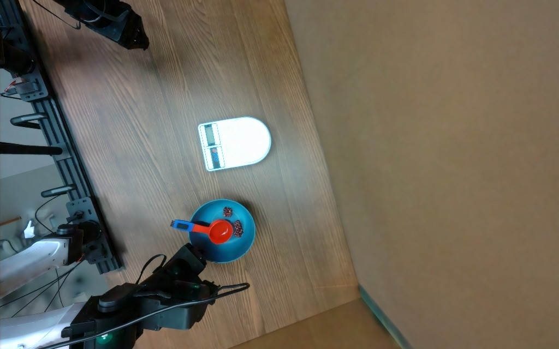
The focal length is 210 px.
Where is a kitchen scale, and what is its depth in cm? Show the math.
Pixel: (239, 137)
Opposite edges: (201, 148), (270, 136)
Size in pixels = √((270 − 201)² + (148 − 136)²) = 70 px
Physical size ≈ 22.3 cm
Depth = focal length × physical size / size in pixels = 210 × 22.3 / 70 = 66.9 cm
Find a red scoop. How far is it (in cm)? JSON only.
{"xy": [218, 230], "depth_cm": 58.5}
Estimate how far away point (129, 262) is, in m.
0.681
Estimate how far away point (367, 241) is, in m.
0.597
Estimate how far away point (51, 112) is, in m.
0.608
